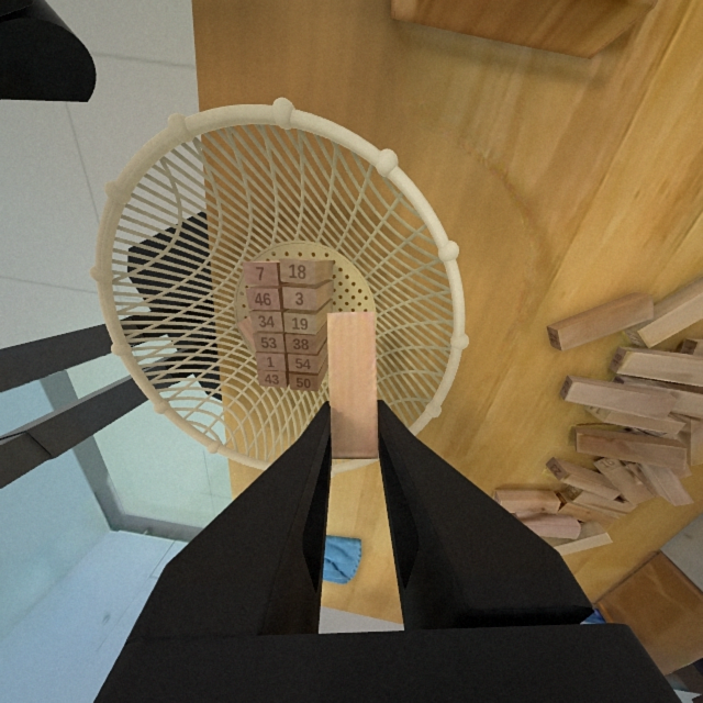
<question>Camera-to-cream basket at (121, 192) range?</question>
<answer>About 125 mm.</answer>
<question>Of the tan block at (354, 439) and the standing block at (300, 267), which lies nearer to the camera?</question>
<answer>The tan block.</answer>
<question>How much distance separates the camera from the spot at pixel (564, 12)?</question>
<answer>About 118 mm.</answer>
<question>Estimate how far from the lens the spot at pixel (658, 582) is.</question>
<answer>About 292 mm.</answer>
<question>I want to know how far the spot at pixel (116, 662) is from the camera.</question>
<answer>About 29 mm.</answer>
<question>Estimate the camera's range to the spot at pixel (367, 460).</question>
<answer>About 184 mm.</answer>
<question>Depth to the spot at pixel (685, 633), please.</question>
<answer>About 264 mm.</answer>
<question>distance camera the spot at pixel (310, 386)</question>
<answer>About 165 mm.</answer>
